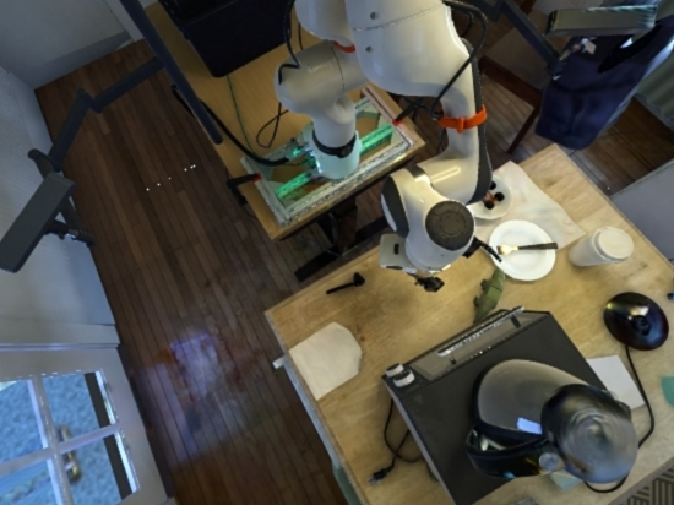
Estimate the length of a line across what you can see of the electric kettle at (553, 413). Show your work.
Physical size: about 14.4 cm
Edge pixels: (550, 473), (556, 369)
Size in pixels = sqrt((556 - 550)^2 + (473 - 369)^2) = 104 px
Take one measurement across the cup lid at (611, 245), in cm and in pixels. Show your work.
Physical size: about 8.5 cm
Edge pixels: (611, 228), (611, 263)
Size in pixels = 263 - 228 = 35 px
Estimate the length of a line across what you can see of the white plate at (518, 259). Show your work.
Physical size: about 14.9 cm
Edge pixels: (497, 266), (553, 264)
Size in pixels = sqrt((553 - 497)^2 + (266 - 264)^2) = 56 px
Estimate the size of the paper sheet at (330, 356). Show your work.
Physical size: about 16.6 cm
Edge pixels: (302, 375), (356, 340)
Size in pixels = sqrt((356 - 302)^2 + (375 - 340)^2) = 64 px
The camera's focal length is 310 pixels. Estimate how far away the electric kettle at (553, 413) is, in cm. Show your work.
Distance = focal length * physical size / size in pixels = 310 * 14.4 / 104 = 42.9 cm
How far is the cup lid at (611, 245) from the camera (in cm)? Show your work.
Distance = focal length * physical size / size in pixels = 310 * 8.5 / 35 = 75.3 cm
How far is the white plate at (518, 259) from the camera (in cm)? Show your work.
Distance = focal length * physical size / size in pixels = 310 * 14.9 / 56 = 82.5 cm
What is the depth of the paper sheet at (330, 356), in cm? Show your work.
Distance = focal length * physical size / size in pixels = 310 * 16.6 / 64 = 80.4 cm
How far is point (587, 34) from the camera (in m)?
0.59
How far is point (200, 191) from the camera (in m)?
2.02
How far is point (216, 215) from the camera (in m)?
1.96
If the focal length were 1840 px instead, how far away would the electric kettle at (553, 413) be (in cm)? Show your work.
Distance = focal length * physical size / size in pixels = 1840 * 14.4 / 104 = 254.8 cm
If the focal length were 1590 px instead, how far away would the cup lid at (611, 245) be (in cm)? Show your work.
Distance = focal length * physical size / size in pixels = 1590 * 8.5 / 35 = 386.1 cm
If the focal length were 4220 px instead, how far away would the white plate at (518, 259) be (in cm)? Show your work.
Distance = focal length * physical size / size in pixels = 4220 * 14.9 / 56 = 1122.8 cm
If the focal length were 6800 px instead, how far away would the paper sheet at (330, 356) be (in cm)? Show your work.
Distance = focal length * physical size / size in pixels = 6800 * 16.6 / 64 = 1763.8 cm
